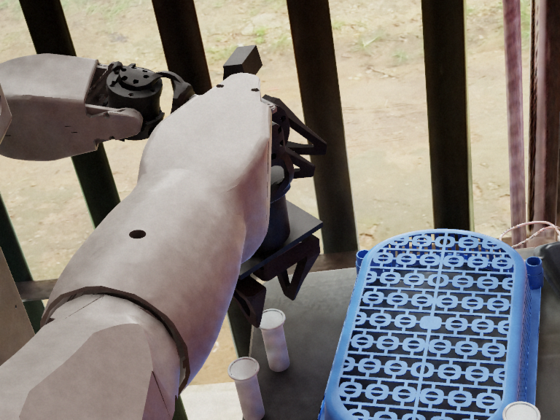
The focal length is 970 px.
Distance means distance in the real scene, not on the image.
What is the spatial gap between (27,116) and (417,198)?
2000mm

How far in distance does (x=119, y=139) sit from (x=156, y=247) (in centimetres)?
51.5

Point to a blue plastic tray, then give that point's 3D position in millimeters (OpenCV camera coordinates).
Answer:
(520, 365), at (228, 147, 917)

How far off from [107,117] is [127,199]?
1.366 feet

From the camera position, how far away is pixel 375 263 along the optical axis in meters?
1.044

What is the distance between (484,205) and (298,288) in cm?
195.8

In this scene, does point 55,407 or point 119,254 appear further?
point 119,254

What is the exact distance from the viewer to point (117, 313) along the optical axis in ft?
1.744

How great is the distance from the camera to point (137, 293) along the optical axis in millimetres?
553

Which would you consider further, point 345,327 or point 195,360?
point 345,327

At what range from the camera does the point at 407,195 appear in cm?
294.6

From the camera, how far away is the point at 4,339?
0.988 m

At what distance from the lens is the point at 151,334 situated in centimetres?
52.9

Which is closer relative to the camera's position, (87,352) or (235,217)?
(87,352)

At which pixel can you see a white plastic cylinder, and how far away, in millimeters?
(270, 325), 981 millimeters

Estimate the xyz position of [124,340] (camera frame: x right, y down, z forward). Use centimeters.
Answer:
(-8.1, 6.8, 50.3)

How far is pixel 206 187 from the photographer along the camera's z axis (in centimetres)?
66.7

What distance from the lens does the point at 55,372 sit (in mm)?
463

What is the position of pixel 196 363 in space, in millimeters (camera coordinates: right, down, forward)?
(-50, 92, 579)
